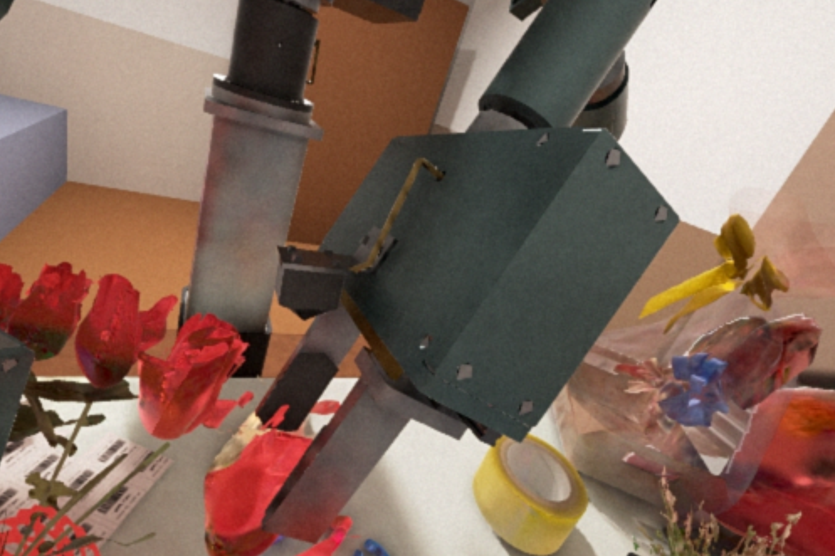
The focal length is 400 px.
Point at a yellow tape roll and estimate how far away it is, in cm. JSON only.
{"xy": [526, 516], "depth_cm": 43.2}
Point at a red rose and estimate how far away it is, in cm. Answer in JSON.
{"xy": [115, 343], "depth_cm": 22.6}
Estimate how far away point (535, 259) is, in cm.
10.3
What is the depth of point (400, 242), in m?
0.15
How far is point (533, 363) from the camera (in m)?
0.11
